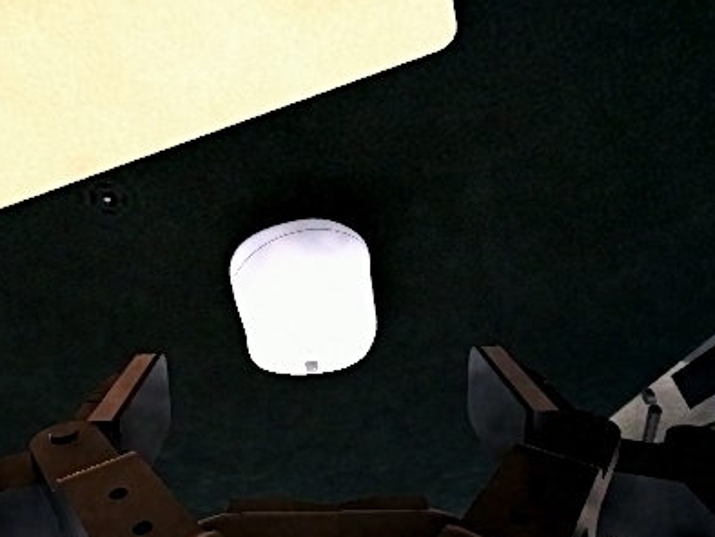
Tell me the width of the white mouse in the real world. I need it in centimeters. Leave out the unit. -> 5.6
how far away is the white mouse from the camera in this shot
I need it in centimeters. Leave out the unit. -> 20.7
